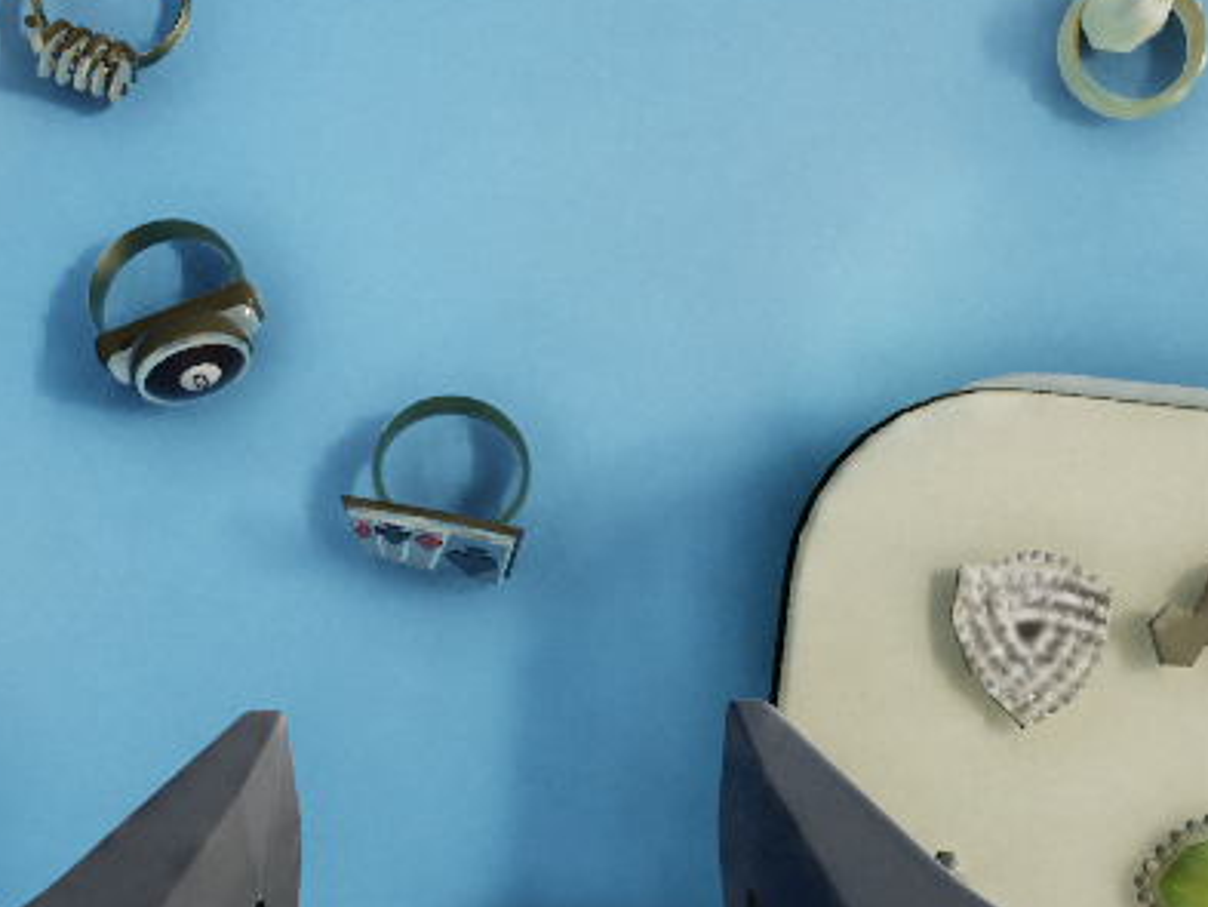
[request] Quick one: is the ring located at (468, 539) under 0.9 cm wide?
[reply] no
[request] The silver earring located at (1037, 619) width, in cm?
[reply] 1.6
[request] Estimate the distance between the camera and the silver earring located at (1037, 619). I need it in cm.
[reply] 15.3
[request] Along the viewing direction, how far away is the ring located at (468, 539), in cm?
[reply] 16.8
